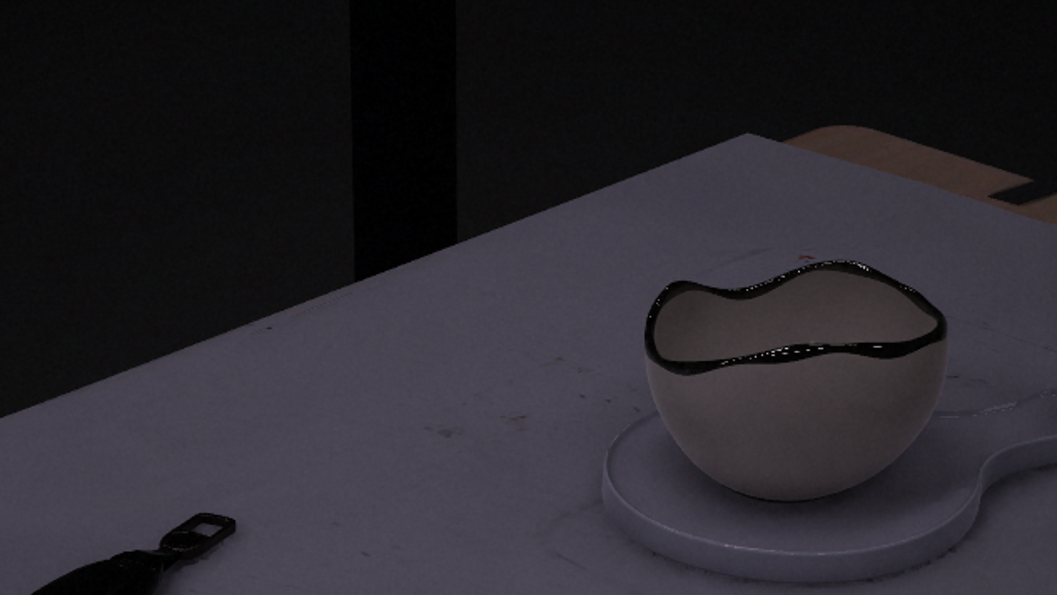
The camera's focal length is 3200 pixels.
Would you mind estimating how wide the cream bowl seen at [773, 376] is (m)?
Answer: 0.13 m.
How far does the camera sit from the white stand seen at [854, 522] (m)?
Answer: 1.41 m.
